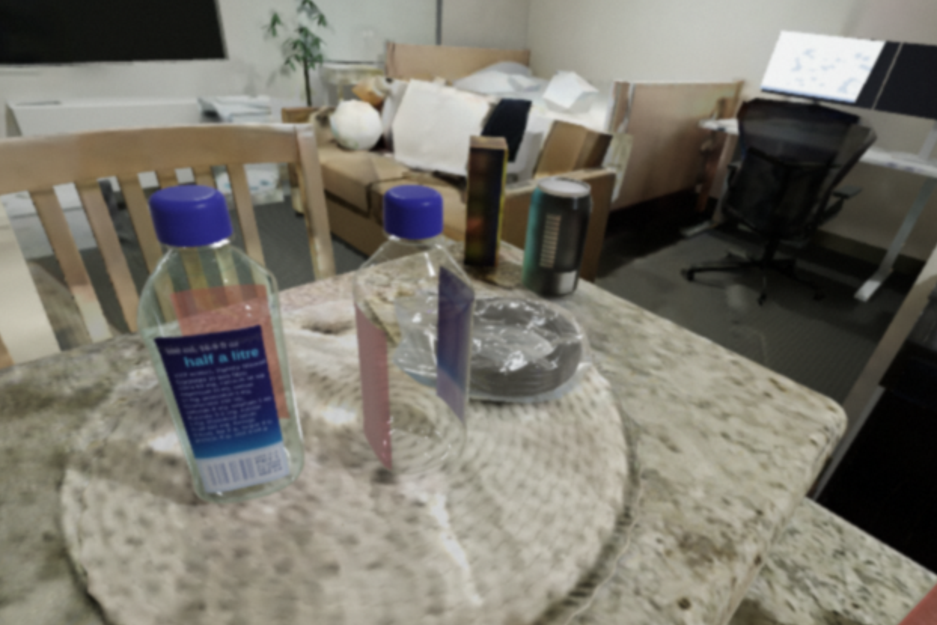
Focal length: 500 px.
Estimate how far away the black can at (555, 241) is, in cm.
53.7
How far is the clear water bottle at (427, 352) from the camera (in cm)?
29.2
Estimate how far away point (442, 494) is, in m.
0.315
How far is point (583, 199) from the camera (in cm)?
50.3
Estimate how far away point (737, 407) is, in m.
0.424
